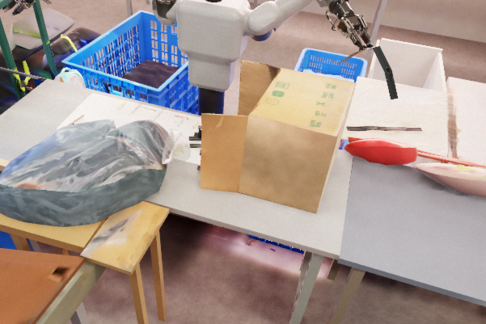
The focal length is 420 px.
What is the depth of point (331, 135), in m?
1.320
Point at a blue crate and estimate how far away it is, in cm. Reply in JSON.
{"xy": [320, 53], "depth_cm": 275.6}
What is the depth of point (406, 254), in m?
1.419
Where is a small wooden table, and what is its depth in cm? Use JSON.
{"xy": [119, 241], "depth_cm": 137.9}
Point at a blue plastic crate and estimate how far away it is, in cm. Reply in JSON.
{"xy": [147, 53], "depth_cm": 324.3}
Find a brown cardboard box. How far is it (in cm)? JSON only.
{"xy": [297, 148], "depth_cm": 138.4}
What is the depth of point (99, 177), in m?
1.401
